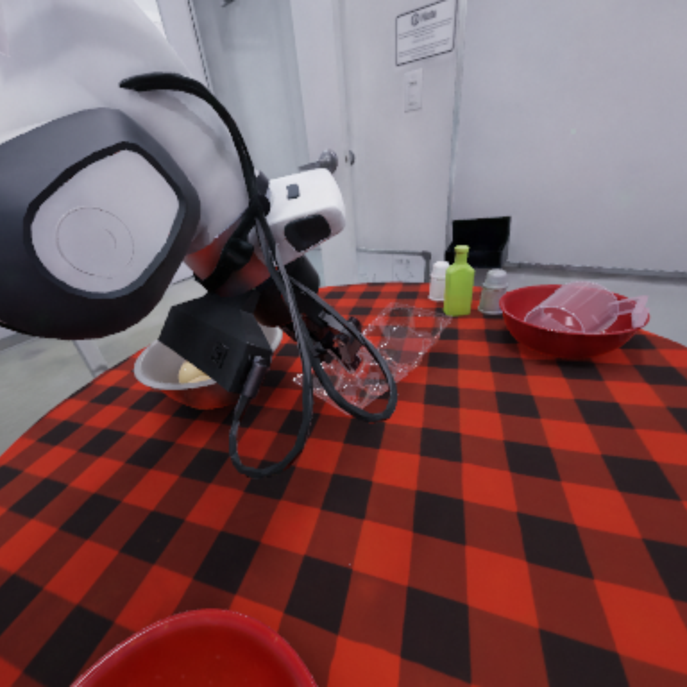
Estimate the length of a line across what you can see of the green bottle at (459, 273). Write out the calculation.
True span ≈ 12.2 cm
Endpoints: (456, 316), (462, 245)
Span in pixels = √((462 − 456)² + (316 − 245)²) = 71 px
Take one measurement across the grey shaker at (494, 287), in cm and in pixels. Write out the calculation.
True span ≈ 7.6 cm
Endpoints: (489, 314), (498, 270)
Span in pixels = √((498 − 489)² + (314 − 270)²) = 45 px
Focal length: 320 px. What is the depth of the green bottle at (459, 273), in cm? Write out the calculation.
Distance = focal length × true span / span in pixels = 320 × 12.2 / 71 = 55.0 cm
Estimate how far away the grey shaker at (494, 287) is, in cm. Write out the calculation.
Distance = focal length × true span / span in pixels = 320 × 7.6 / 45 = 54.0 cm
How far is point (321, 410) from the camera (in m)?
0.407
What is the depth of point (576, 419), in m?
0.343
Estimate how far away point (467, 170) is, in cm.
118.8
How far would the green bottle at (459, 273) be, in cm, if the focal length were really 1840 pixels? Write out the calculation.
Distance = focal length × true span / span in pixels = 1840 × 12.2 / 71 = 316.2 cm
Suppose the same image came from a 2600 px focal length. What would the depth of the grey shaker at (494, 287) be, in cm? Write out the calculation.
Distance = focal length × true span / span in pixels = 2600 × 7.6 / 45 = 439.1 cm
